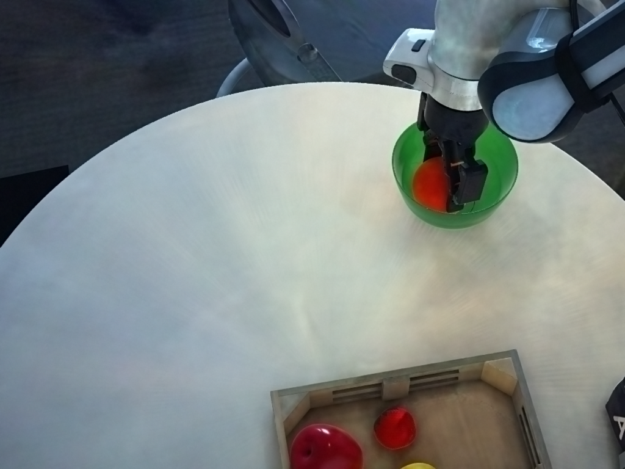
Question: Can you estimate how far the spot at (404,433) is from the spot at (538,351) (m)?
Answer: 0.20 m

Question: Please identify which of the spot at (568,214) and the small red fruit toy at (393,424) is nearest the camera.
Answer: The small red fruit toy at (393,424)

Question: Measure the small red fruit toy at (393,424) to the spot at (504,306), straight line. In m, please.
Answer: 0.22 m

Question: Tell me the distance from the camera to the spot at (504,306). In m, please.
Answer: 1.26 m

